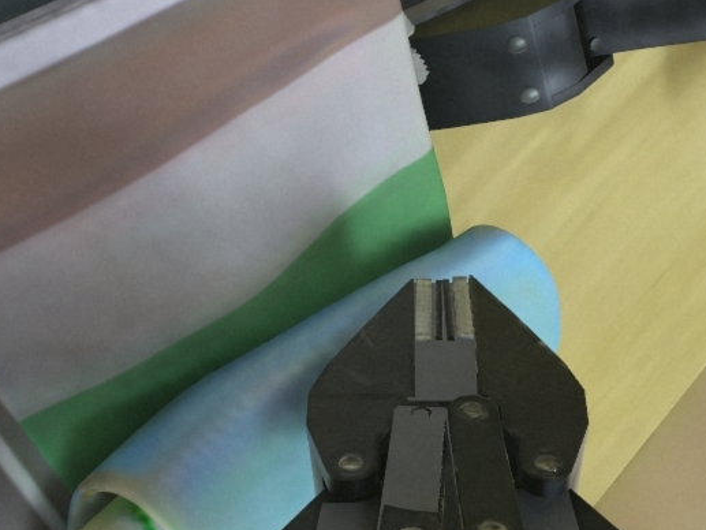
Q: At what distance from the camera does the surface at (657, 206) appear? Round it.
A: 40 cm
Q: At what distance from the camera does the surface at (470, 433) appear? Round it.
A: 14 cm
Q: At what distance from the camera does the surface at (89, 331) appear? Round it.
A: 17 cm
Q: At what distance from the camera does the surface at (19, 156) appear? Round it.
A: 16 cm
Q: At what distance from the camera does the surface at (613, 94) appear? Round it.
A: 34 cm
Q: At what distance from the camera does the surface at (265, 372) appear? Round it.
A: 18 cm
